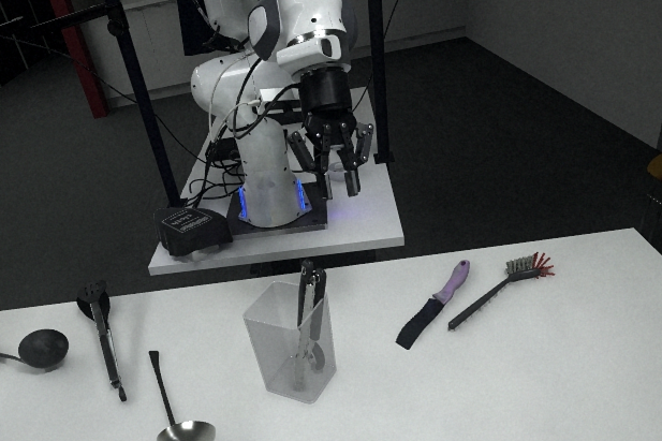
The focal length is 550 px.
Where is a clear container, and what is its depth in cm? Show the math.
Pixel: (302, 376)
Endpoints: (282, 281), (296, 400)
Apparent size = √((296 − 282)² + (400 − 281)²) = 120 px
True size ≈ 19.4 cm
Distance = focal length × true size / apparent size = 550 × 19.4 / 120 = 88.9 cm
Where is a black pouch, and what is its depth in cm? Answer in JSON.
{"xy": [187, 237], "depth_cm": 124.3}
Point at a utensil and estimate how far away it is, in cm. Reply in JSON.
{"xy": [515, 264], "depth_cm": 103.8}
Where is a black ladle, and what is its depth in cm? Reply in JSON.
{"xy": [52, 347], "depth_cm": 104.6}
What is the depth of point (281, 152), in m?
1.263
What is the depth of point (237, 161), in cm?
169.0
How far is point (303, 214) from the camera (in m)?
1.360
